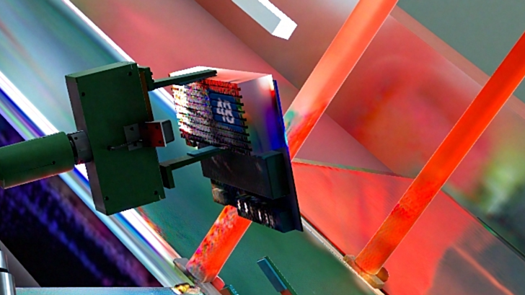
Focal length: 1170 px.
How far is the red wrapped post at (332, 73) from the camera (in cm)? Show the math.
Real size ≈ 5.3 cm
Edge pixels: (318, 63), (343, 80)
Size in pixels = √((343 - 318)² + (80 - 63)²) = 30 px
Distance = focal length · real size / size in pixels = 1170 · 5.3 / 30 = 206.7 cm
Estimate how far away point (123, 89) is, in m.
1.258
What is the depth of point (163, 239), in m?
2.170
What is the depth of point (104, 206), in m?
1.270
